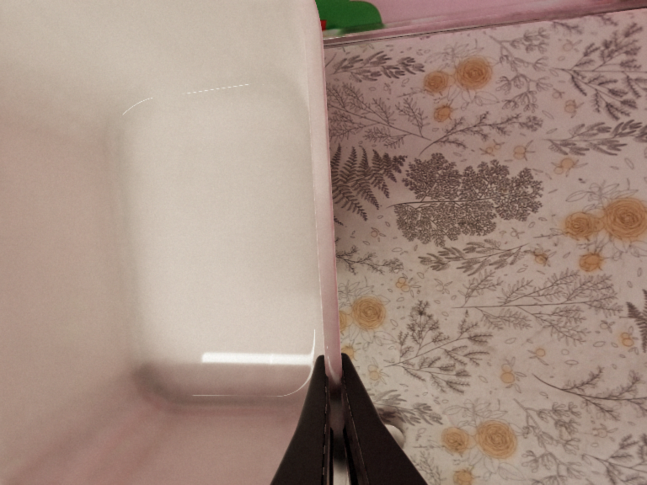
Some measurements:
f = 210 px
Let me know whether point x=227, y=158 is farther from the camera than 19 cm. no
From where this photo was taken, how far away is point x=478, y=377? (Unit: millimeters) Roughly 227 mm.
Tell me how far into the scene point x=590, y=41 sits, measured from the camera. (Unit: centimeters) Somewhere near 22.6 cm.
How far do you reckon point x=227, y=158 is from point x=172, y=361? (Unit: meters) I'd say 0.150 m.
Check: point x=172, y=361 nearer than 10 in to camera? yes
